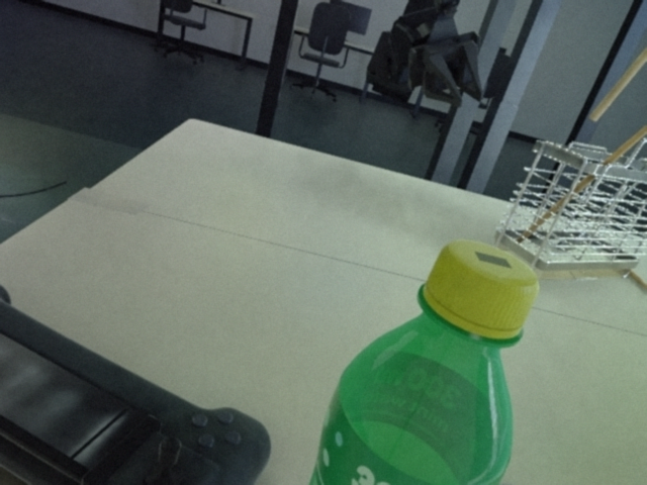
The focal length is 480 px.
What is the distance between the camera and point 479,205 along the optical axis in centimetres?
80.1

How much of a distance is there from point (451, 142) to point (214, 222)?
0.86 m

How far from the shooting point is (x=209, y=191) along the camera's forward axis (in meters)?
0.56

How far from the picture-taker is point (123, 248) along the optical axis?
0.40m

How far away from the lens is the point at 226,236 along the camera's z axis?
1.536ft

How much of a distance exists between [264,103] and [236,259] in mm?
1180

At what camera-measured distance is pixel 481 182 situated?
123.8 cm

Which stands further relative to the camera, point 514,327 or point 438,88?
point 438,88

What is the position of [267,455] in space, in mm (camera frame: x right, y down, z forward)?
(-27, 101, 230)

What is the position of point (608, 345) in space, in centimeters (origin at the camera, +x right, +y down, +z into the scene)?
(27.8, 10.0, 47.2)

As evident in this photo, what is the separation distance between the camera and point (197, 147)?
694mm

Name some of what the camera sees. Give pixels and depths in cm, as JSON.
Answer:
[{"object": "wooden chopstick", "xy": [634, 70], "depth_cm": 48.7}, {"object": "wire basket", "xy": [608, 263], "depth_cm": 59.5}]

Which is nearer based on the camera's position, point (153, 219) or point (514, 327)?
point (514, 327)

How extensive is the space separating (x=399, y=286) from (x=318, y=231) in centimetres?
11.7

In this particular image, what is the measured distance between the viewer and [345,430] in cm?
15.2

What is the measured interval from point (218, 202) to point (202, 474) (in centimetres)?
37.5

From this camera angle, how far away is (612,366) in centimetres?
43.7

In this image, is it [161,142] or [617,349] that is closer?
[617,349]
